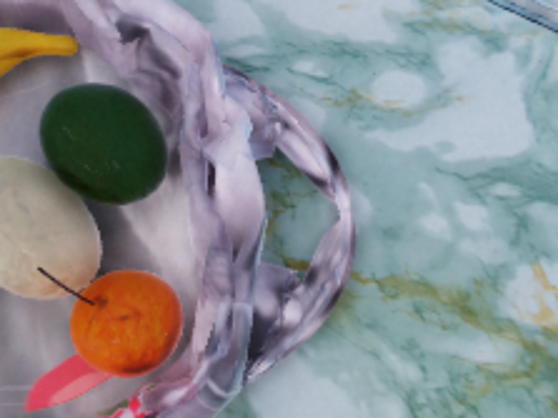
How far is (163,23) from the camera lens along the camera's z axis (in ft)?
0.926

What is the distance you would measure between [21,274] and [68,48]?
5.83 inches

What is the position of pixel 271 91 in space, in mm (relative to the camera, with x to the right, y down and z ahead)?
(-5, -66, 308)

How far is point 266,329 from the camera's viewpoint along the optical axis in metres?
0.279

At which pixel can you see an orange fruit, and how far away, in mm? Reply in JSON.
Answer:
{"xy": [136, 316], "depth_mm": 243}

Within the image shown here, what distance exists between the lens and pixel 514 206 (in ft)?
0.923

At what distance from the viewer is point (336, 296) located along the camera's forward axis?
0.276 meters

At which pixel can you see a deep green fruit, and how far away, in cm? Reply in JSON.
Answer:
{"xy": [83, 141], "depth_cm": 25.6}

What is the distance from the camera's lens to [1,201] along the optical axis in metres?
0.250

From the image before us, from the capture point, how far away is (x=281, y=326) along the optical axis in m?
0.273

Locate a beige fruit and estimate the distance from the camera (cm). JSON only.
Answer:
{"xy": [56, 226], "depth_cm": 25.3}

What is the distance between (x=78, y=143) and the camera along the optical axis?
10.08 inches

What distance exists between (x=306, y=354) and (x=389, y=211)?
8.7cm

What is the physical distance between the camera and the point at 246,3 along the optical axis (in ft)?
1.096

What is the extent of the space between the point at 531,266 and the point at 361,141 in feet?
0.356

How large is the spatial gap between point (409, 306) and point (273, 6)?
194 mm

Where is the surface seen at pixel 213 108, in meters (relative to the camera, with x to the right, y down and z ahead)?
(-0.033, -0.050, 0.274)
